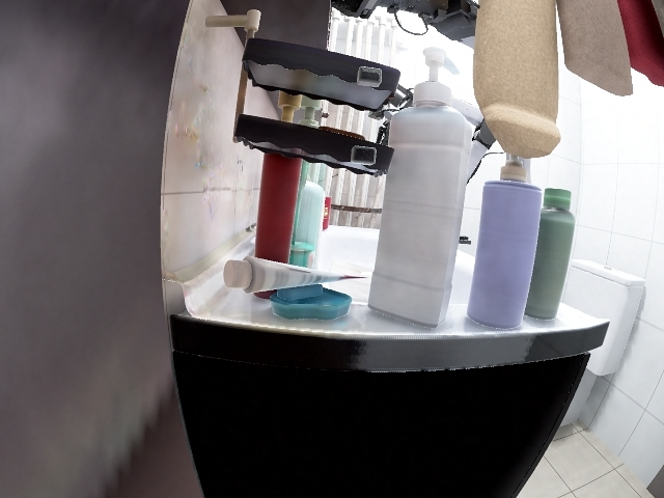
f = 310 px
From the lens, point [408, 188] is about 0.30m away.
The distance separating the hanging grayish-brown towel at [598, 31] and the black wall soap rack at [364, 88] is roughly 0.35m.
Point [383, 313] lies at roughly 0.33m from the camera.
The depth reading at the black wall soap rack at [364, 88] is 0.25m.
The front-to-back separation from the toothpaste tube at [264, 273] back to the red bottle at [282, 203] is 0.05m.
